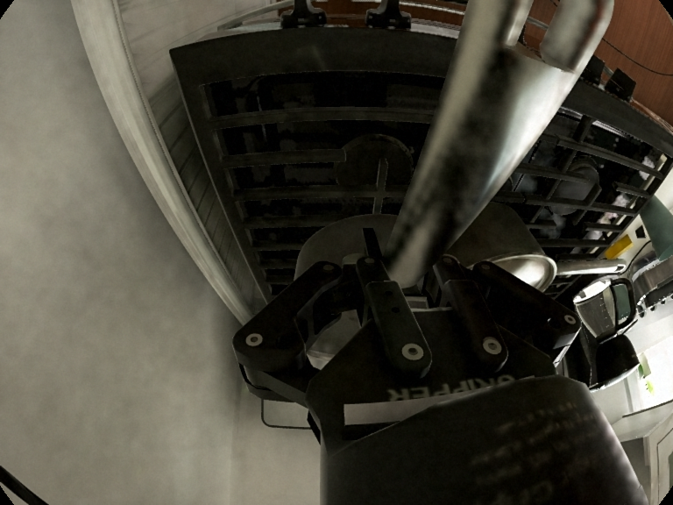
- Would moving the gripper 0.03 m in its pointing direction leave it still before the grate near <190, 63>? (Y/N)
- Y.
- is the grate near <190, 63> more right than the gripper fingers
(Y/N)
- N.
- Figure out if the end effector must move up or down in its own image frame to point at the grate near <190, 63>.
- Up.
